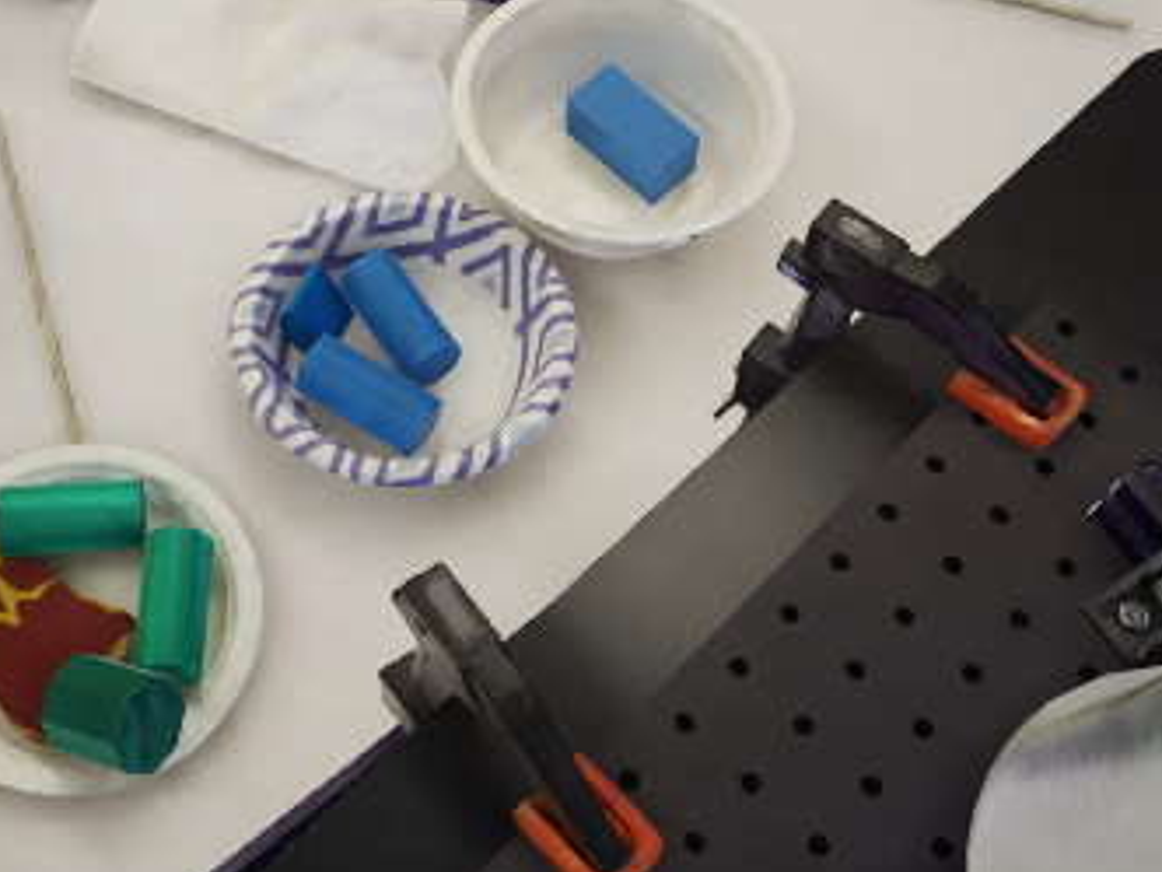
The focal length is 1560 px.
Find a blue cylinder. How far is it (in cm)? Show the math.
Position in the image: (407, 316)
Opposite edges: (357, 259), (441, 377)
Apparent span = √((441 − 357)² + (377 − 259)²) = 145 px
True span ≈ 6.5 cm
Depth = focal length × true span / apparent span = 1560 × 6.5 / 145 = 69.9 cm
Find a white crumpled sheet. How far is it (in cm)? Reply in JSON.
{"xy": [215, 50], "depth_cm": 78.1}
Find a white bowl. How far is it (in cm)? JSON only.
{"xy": [754, 131], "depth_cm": 73.0}
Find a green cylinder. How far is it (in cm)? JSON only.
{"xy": [173, 607], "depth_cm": 62.4}
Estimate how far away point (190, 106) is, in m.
0.769
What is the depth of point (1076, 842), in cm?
37.8
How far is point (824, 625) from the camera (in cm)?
48.7
